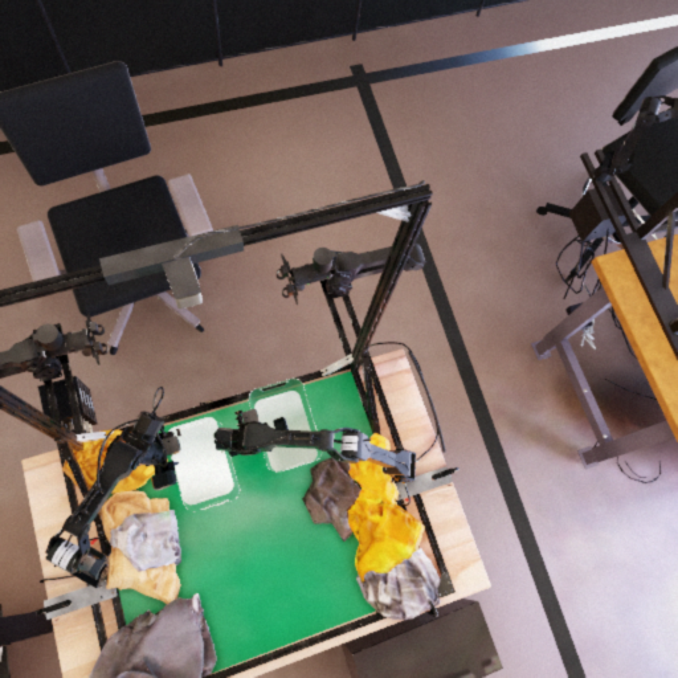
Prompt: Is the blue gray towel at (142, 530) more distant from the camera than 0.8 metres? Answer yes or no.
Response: Yes.

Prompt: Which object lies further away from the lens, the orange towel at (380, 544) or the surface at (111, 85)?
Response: I'd go with the surface at (111, 85).

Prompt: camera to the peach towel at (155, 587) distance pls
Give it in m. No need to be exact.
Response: It's about 1.8 metres away.

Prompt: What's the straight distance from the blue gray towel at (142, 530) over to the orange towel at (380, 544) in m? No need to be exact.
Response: Roughly 0.7 metres in a straight line.

